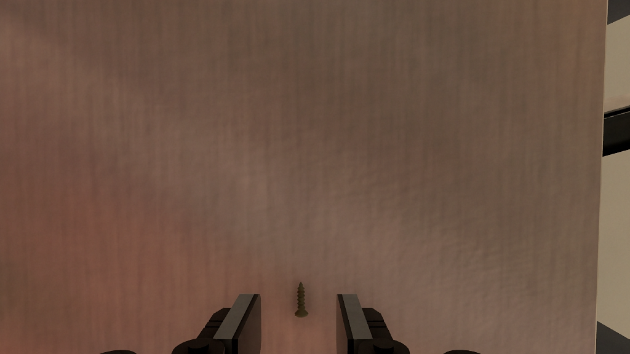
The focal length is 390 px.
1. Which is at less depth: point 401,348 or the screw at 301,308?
point 401,348
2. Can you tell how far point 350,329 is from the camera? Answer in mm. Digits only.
107
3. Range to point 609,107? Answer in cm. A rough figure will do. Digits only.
43
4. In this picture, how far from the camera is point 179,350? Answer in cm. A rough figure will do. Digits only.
9
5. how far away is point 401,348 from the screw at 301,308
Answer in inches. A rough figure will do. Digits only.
3
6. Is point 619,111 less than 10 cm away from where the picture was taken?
No
